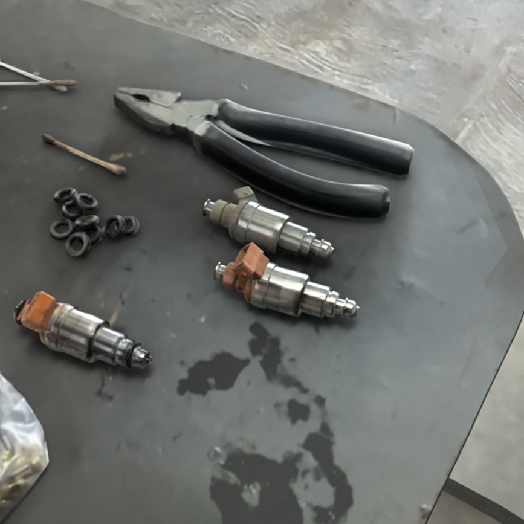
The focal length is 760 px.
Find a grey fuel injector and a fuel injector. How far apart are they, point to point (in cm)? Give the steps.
Grey fuel injector: pixel (292, 240), depth: about 41.3 cm
Fuel injector: pixel (275, 287), depth: about 39.0 cm
Gap in the image plane: about 2.6 cm
Depth gap = 41.3 - 39.0 = 2.3 cm
Straight-line distance = sqrt(gap in the image plane^2 + depth gap^2) = sqrt(2.6^2 + 2.3^2) = 3.5 cm
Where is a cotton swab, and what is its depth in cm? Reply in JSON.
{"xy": [115, 170], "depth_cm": 47.2}
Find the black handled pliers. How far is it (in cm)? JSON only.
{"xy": [208, 138], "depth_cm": 46.6}
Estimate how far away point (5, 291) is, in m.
0.424
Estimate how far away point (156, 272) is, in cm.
42.7
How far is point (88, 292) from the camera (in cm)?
42.1
